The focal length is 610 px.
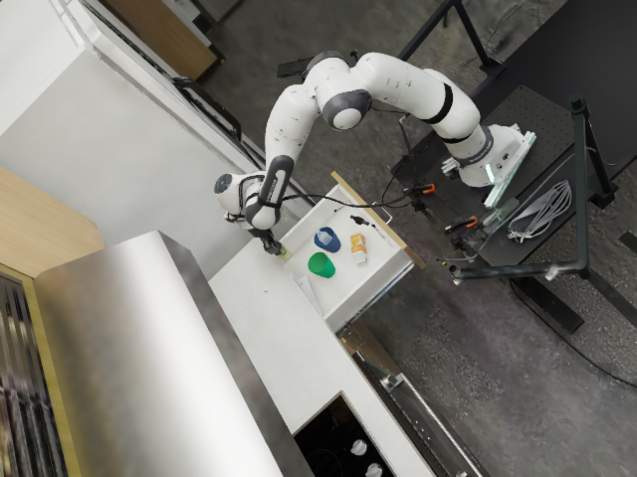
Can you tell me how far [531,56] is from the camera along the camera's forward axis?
2070 millimetres

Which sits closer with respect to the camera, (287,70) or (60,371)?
(60,371)

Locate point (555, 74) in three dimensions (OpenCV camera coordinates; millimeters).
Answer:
(767, -532, 1987)

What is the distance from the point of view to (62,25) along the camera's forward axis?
5.695 feet

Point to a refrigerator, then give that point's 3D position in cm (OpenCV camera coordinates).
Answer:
(99,45), at (-57.3, -50.5, 160.5)

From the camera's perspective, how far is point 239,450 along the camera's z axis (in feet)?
3.156

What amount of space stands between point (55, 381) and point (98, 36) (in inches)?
36.62

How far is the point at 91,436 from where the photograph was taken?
99.5 cm

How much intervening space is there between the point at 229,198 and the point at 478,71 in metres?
1.922

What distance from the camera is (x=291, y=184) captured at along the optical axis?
267.8 centimetres

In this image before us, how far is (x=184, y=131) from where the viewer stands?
6.147 ft

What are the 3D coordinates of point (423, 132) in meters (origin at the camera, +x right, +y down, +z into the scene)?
(0.538, -0.543, 3.149)

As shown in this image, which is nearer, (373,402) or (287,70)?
(373,402)

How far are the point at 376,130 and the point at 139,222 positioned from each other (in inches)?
66.79

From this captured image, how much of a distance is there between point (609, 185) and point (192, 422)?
1.294 m

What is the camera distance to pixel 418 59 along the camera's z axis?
3408mm

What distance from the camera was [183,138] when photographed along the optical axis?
74.25 inches

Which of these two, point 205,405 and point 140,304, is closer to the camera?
point 205,405

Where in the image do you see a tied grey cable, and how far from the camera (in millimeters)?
(546, 201), 1778 millimeters

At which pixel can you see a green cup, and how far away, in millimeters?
(319, 260), 2125 millimeters
